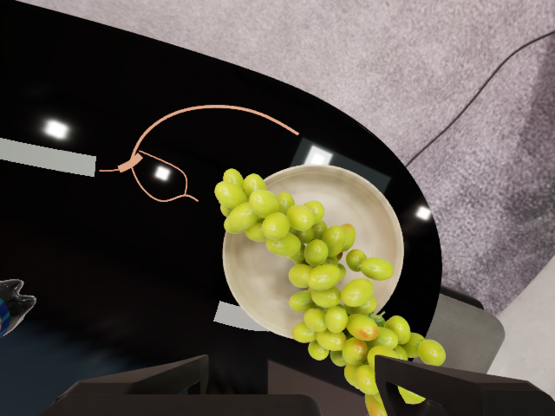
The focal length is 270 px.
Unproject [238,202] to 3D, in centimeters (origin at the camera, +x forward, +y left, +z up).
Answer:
(22.3, 3.3, 0.5)

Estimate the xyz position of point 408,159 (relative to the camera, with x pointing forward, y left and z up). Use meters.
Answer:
(0.694, -0.337, 0.123)

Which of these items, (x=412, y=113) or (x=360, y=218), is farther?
(x=412, y=113)

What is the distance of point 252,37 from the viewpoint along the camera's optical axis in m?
0.649

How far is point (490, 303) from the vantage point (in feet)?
2.457

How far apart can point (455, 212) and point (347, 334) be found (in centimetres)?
61.4

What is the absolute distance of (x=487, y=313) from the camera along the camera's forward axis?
1.924ft

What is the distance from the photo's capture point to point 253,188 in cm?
23.0

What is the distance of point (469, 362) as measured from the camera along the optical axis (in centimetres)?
56.1

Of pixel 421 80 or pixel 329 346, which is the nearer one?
pixel 329 346

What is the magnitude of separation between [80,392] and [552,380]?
120.5 centimetres

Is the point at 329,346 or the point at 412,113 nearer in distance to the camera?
the point at 329,346

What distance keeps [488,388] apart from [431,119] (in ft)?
2.444

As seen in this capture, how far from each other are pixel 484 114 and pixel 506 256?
381 millimetres

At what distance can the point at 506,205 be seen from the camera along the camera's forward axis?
71.5cm

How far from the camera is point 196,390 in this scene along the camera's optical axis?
0.422 ft

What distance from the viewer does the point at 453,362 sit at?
1.837ft
